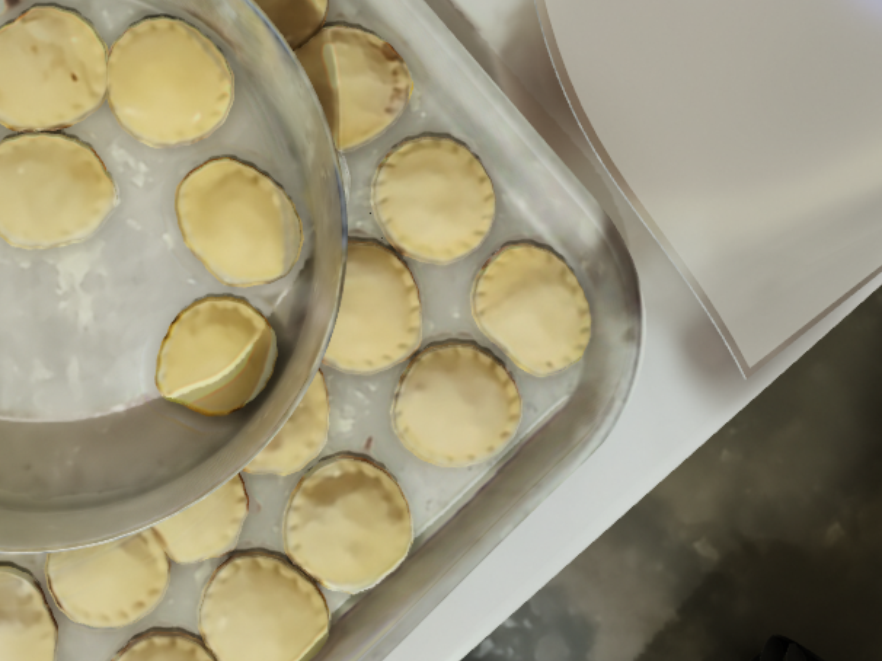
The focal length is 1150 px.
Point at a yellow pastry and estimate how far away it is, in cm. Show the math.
Location: (31, 204)
Endpoints: (48, 132), (48, 248)
Size in the image = 248 - 132 = 116 px
Real size ≈ 5.0 cm
Distance = focal length × real size / size in the image = 1150 × 5.0 / 116 = 49.6 cm
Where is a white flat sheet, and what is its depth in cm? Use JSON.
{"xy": [751, 3], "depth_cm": 53.1}
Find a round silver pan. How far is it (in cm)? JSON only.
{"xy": [56, 408], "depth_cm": 50.0}
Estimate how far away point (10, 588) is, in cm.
50.4
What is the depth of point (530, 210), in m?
0.526
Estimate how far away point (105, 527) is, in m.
0.462
